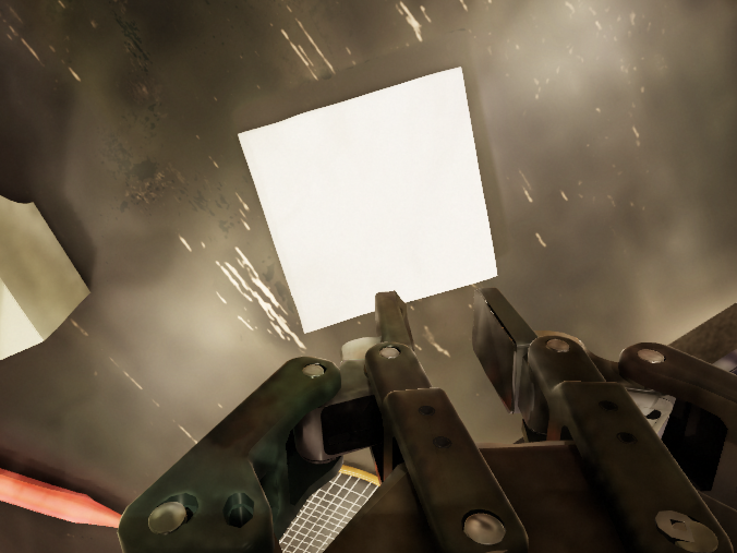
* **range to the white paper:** 41.9cm
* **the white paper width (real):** 16.5cm
